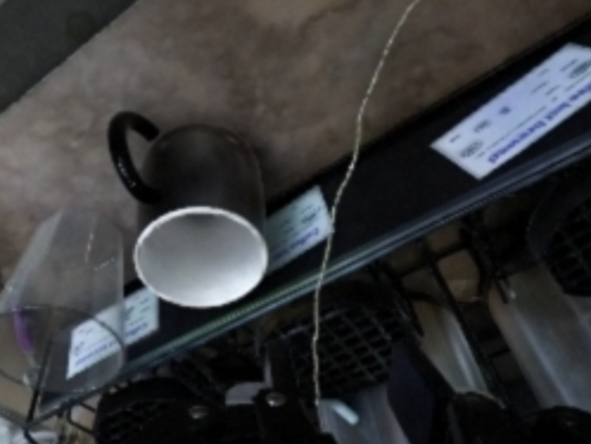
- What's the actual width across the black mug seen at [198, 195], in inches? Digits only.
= 3.4
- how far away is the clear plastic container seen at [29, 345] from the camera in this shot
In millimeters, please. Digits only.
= 383
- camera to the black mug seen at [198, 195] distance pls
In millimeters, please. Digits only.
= 296
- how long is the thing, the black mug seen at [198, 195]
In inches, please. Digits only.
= 4.8
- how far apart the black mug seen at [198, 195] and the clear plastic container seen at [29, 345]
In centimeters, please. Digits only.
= 18.2
